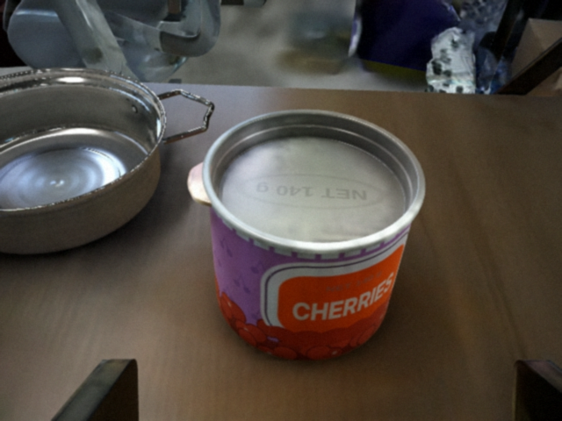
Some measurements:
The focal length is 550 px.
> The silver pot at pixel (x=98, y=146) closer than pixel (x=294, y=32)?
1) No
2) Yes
2)
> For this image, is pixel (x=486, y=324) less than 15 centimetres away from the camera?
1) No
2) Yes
1)
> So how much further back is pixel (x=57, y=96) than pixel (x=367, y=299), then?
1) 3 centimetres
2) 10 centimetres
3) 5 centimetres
2)
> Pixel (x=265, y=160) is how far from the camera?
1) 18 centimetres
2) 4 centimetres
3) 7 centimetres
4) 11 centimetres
1)
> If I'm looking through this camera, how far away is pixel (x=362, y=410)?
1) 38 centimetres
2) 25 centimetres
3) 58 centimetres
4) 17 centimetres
4)
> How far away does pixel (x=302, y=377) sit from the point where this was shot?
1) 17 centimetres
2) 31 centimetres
1)
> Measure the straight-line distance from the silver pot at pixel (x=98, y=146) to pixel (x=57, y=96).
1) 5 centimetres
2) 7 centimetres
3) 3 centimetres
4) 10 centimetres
3)
